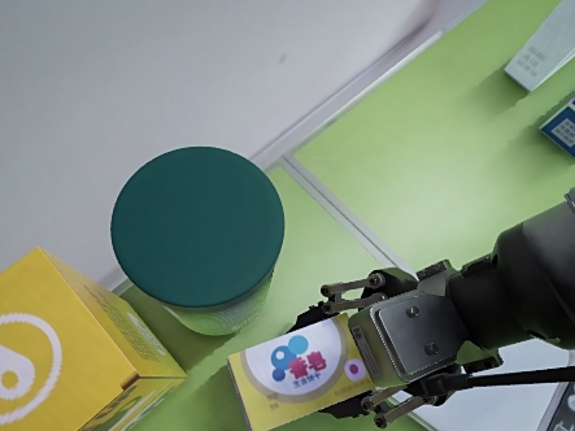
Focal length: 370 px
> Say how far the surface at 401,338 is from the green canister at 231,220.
114 millimetres
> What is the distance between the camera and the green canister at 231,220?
222 millimetres
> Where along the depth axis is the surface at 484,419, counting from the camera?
303 millimetres
